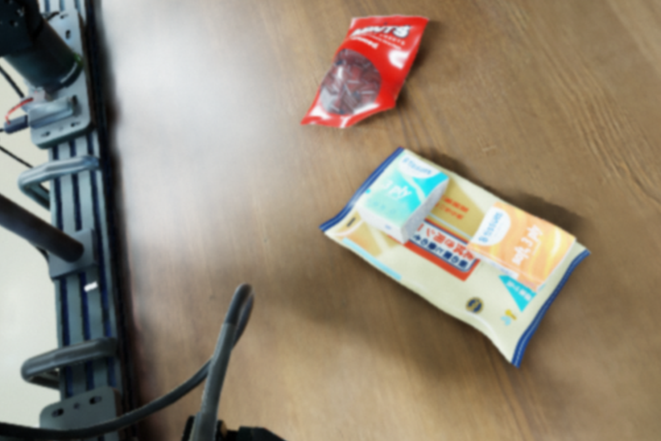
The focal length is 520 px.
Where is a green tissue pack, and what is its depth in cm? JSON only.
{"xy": [385, 206], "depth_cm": 45.7}
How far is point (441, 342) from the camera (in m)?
0.461
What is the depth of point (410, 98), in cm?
56.4
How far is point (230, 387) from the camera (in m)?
0.474
